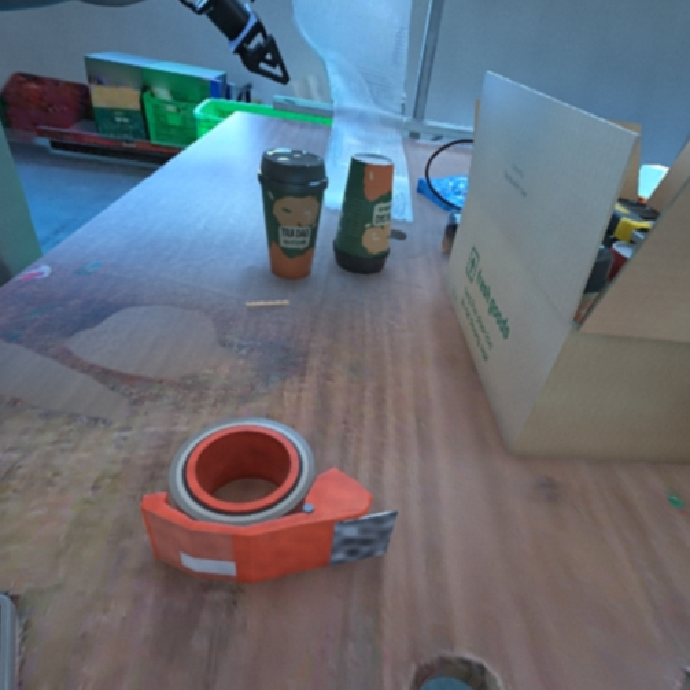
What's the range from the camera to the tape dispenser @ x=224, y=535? 25.2 cm
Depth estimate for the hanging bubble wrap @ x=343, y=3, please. 134.1 cm
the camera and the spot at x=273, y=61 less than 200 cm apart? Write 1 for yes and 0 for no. 1
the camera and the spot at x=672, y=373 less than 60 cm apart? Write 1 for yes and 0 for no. 1
